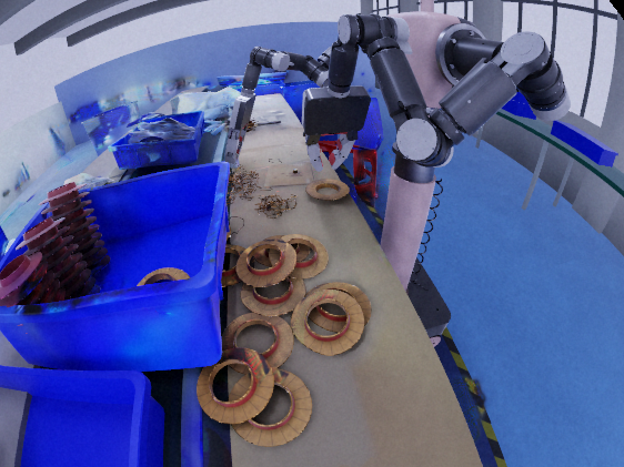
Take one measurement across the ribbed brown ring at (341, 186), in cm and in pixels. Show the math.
Real span ≈ 13.5 cm
Opposite edges: (305, 189), (349, 189)
Apparent span = 349 - 305 = 44 px
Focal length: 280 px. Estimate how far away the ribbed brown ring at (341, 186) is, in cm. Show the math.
Distance = focal length × real span / apparent span = 280 × 13.5 / 44 = 85.9 cm
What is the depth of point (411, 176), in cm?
79.9
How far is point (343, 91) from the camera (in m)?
0.497
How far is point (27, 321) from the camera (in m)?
0.313
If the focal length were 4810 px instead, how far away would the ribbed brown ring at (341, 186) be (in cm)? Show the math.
Distance = focal length × real span / apparent span = 4810 × 13.5 / 44 = 1475.8 cm
